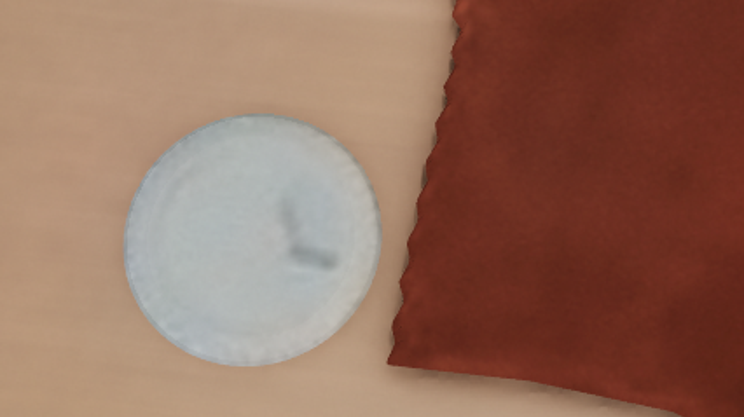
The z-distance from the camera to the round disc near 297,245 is 87.8 cm.
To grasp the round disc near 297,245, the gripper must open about 7.9 cm.
